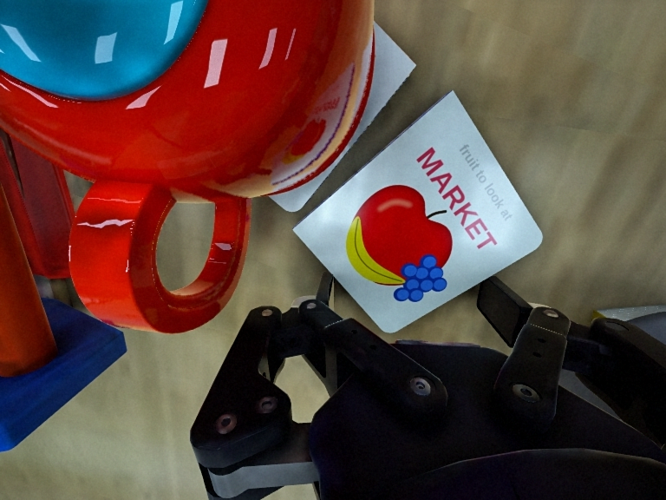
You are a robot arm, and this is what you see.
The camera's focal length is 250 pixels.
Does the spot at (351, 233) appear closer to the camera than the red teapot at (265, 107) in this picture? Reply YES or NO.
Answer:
NO
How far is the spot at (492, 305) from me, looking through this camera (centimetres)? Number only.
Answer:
13.7
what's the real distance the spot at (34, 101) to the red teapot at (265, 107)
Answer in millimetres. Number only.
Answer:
43
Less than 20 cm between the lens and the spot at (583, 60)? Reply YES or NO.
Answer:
YES
